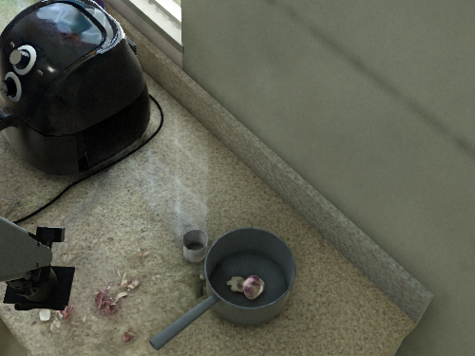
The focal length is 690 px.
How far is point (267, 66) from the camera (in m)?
1.323
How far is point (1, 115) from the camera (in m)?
1.377
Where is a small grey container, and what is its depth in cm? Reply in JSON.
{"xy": [198, 252], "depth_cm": 135.1}
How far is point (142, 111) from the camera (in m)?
1.493
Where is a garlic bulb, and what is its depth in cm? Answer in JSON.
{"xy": [247, 285], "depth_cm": 135.0}
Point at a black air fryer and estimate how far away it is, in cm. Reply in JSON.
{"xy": [56, 80], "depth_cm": 131.0}
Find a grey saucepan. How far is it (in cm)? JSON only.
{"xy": [255, 253], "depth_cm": 140.5}
